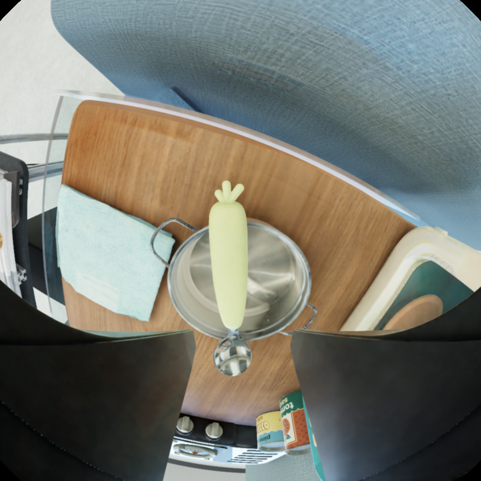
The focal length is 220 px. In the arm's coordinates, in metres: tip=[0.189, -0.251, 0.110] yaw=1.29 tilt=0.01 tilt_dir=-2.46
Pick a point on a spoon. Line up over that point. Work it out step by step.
Spoon: pixel (229, 258)
Going straight down, the gripper lands at: (242, 290)
Gap right in the image ~ -0.008 m
Gap up in the image ~ 0.023 m
Image right, in the arm's axes = (cos(yaw), sin(yaw)) = (cos(1.29), sin(1.29)) = (0.277, 0.961)
Image up, in the arm's axes = (-sin(yaw), cos(yaw)) = (-0.961, 0.277)
Move = gap right * image right + gap up * image up = -0.008 * (0.277, 0.961) + 0.023 * (-0.961, 0.277) = (-0.024, -0.001) m
Target = tip + move = (0.189, -0.251) + (-0.024, -0.001) = (0.165, -0.252) m
Length of the move = sqrt((-0.024)**2 + (-0.001)**2) = 0.024 m
Lined up already (within 0.02 m)? 0.024 >= 0.02, so no
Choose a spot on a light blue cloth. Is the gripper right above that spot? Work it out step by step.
Light blue cloth: pixel (125, 261)
Going straight down, the gripper lands at: (242, 290)
Gap right in the image ~ -0.097 m
Gap up in the image ~ -0.002 m
Image right, in the arm's axes = (cos(yaw), sin(yaw)) = (cos(1.29), sin(1.29)) = (0.277, 0.961)
Image up, in the arm's axes = (-sin(yaw), cos(yaw)) = (-0.961, 0.277)
Move = gap right * image right + gap up * image up = -0.097 * (0.277, 0.961) + (-0.002) * (-0.961, 0.277) = (-0.025, -0.094) m
Target = tip + move = (0.189, -0.251) + (-0.025, -0.094) = (0.164, -0.345) m
Length of the move = sqrt((-0.025)**2 + (-0.094)**2) = 0.097 m
Lined up (within 0.02 m)? 0.097 >= 0.02, so no
